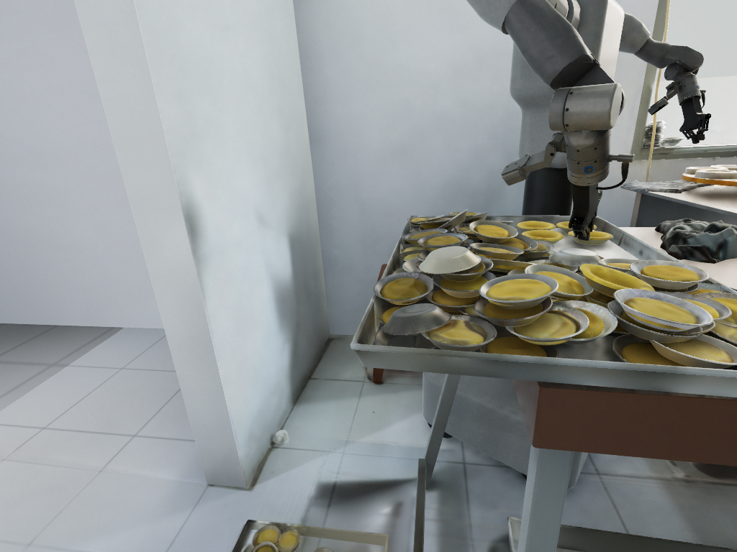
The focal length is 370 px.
The distance between the lens and the filled oval dish at <648, 313> is 33.3 cm.
Going straight from the grey cloth at <705, 239> to the filled oval dish at <648, 313> covers 44.0 cm.
The surface at <530, 251> sits 57.8 cm from the camera.
The estimated depth of the surface at <348, 162> from the camera is 179.1 cm.
From the surface at <540, 330> to the surface at <517, 203> it is 151.8 cm.
In the comparison between the surface at <517, 203> and the grey cloth at <705, 239>, the closer to the camera is the grey cloth at <705, 239>.
